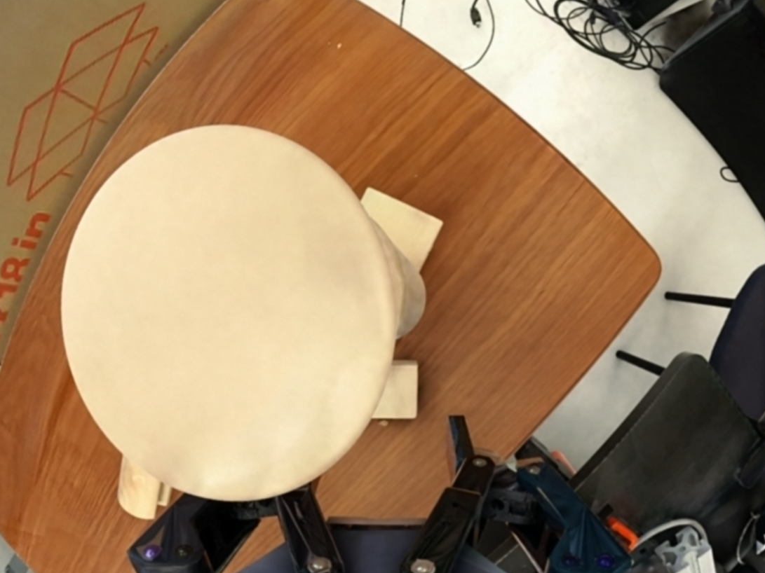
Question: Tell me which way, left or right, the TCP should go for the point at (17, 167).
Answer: Confirmed: left.

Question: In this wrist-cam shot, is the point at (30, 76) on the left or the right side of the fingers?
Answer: Left, I think.

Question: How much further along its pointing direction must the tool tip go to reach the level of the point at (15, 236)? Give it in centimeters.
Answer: 5.4 cm more.

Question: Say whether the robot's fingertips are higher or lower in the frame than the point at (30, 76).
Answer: In the frame, the robot's fingertips appear lower than the point at (30, 76).

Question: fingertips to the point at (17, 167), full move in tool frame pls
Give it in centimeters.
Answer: The hand-frame displacement from the fingertips to the point at (17, 167) is 25.1 cm left, 15.0 cm up and 3.5 cm forward.

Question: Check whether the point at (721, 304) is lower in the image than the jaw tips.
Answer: No.

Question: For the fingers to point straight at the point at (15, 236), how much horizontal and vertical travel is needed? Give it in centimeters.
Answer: 28.0 cm left and 10.3 cm up to line up with the point at (15, 236).

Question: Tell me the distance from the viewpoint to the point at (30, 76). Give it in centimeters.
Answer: Close to 15.5 cm.

